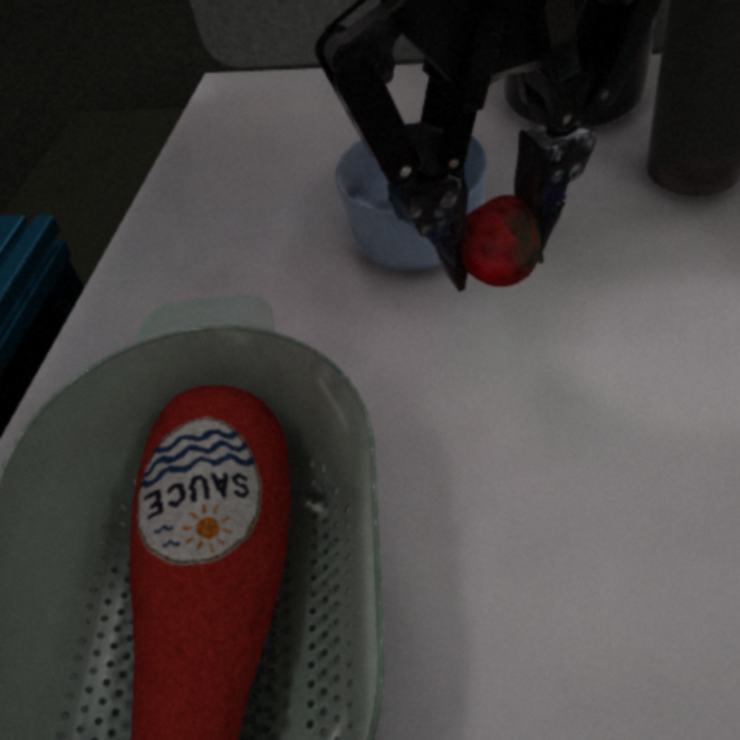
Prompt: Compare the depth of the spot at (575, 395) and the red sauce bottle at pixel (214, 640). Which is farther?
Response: The spot at (575, 395), it's more distant.

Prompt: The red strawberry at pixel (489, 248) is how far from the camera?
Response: 333 mm or so.

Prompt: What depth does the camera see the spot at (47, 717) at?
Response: 344 mm.

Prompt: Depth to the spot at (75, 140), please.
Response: 1862 mm.

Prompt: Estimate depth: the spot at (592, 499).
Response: The spot at (592, 499) sits about 410 mm away.

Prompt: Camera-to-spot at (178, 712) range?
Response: The spot at (178, 712) sits about 303 mm away.

